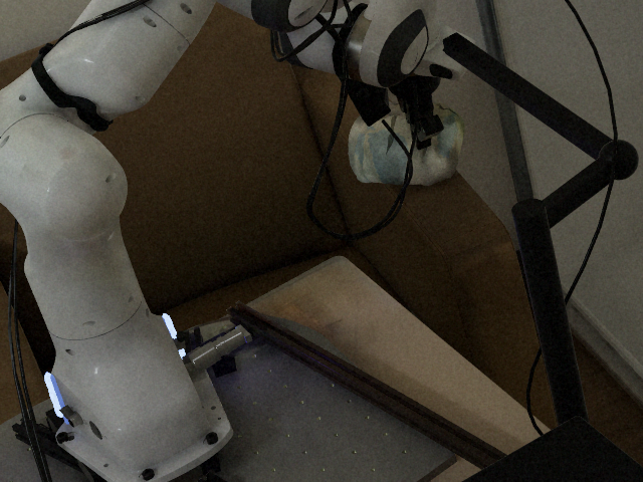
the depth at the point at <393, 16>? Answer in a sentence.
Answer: The camera is 2.42 m from the point at <393, 16>.
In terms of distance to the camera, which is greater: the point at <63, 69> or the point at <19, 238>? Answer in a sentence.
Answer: I think the point at <19, 238>.
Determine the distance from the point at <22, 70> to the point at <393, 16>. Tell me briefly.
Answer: Around 0.80 m, point to point.
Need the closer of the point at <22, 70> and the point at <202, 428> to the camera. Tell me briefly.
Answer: The point at <202, 428>, I think.
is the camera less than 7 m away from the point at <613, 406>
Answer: yes
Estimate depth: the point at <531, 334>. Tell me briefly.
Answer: Roughly 2.71 m from the viewpoint.
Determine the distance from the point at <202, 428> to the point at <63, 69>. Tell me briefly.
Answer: Just about 0.42 m.
